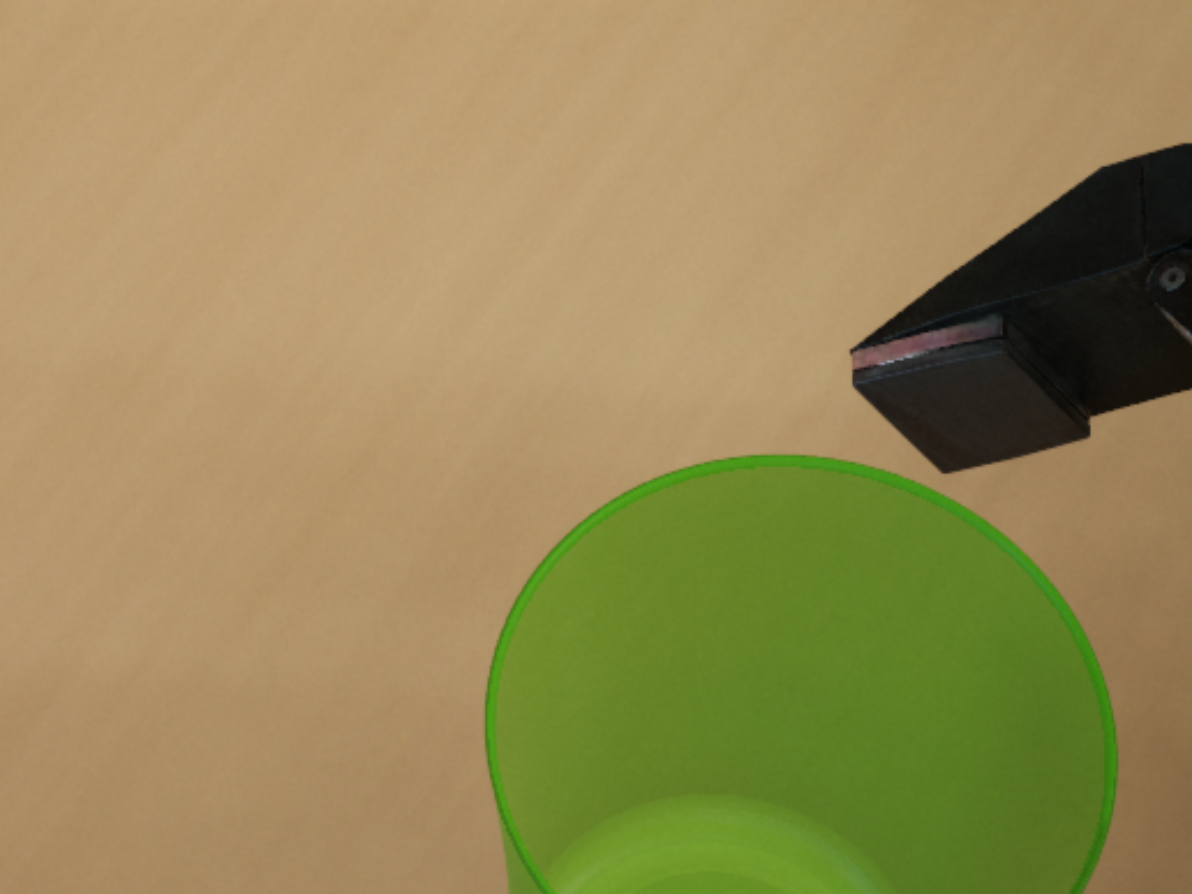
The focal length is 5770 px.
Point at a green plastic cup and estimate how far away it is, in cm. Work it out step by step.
Position in the image: (726, 733)
Edges: (492, 781), (1118, 781)
Span in pixels = 1118 - 492 = 626 px
Actual span ≈ 7.9 cm
Depth = focal length · actual span / span in pixels = 5770 · 7.9 / 626 = 72.8 cm
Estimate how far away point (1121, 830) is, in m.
0.79
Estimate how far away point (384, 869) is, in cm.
77.2
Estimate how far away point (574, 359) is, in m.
0.81
